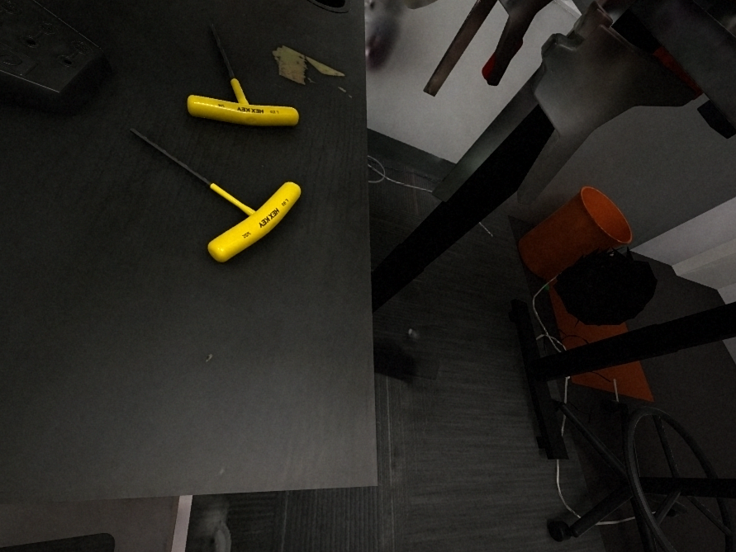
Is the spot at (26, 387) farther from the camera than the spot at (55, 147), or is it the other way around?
spot at (55, 147)
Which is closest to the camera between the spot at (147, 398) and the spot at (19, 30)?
spot at (147, 398)
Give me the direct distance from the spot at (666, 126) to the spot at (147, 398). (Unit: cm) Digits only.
190.5
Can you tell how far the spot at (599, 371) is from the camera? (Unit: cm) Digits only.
150.4
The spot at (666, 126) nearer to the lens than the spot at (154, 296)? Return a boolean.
False
